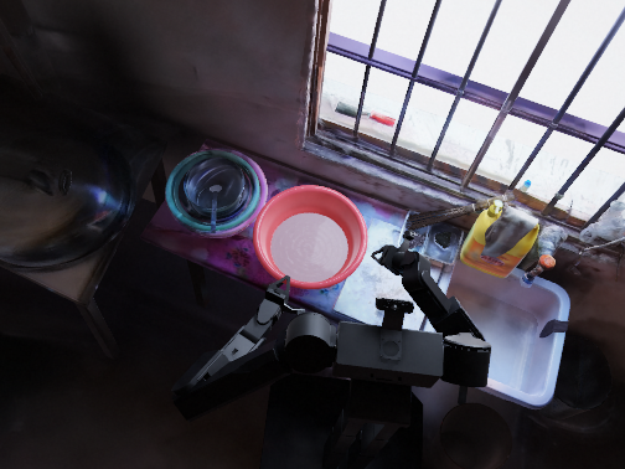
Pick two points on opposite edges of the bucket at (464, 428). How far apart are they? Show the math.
Physical span ≈ 28.6 cm
Edge pixels: (435, 436), (511, 436)
Apparent span = 511 - 435 = 76 px
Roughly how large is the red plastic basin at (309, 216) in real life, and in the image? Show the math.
Physical span ≈ 37.4 cm
Edge pixels: (253, 236), (367, 236)
Apparent span = 367 - 253 = 114 px
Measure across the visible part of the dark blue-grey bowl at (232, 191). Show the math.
Physical span ≈ 20.7 cm
Edge pixels: (183, 187), (243, 187)
Apparent span = 243 - 183 = 60 px
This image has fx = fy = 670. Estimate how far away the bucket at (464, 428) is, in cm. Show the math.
Depth = focal length * physical span / apparent span = 670 * 28.6 / 76 = 252.1 cm
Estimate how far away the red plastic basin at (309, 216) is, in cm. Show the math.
Depth = focal length * physical span / apparent span = 670 * 37.4 / 114 = 219.8 cm
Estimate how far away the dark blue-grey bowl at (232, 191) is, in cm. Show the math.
Depth = focal length * physical span / apparent span = 670 * 20.7 / 60 = 231.2 cm
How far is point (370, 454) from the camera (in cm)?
214.9
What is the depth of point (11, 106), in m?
2.624
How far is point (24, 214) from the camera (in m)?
2.295
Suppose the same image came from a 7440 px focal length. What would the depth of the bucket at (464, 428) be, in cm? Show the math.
Depth = focal length * physical span / apparent span = 7440 * 28.6 / 76 = 2799.8 cm
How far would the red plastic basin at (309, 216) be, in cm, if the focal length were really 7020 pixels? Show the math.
Depth = focal length * physical span / apparent span = 7020 * 37.4 / 114 = 2303.1 cm
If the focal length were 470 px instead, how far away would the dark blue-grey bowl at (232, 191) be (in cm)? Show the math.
Depth = focal length * physical span / apparent span = 470 * 20.7 / 60 = 162.2 cm
